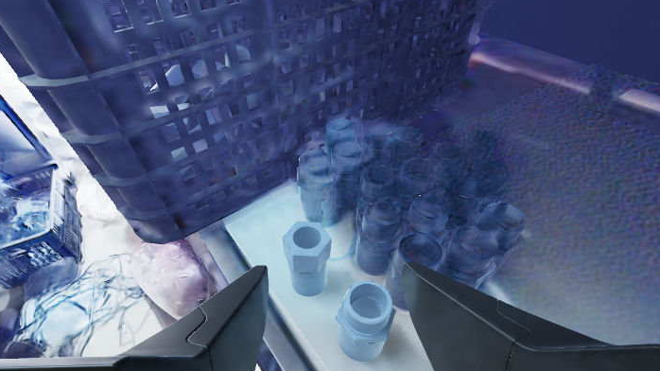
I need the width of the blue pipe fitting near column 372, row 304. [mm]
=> 31 mm
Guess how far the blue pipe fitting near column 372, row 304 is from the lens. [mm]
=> 193 mm
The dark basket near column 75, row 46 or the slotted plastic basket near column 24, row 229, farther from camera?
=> The slotted plastic basket
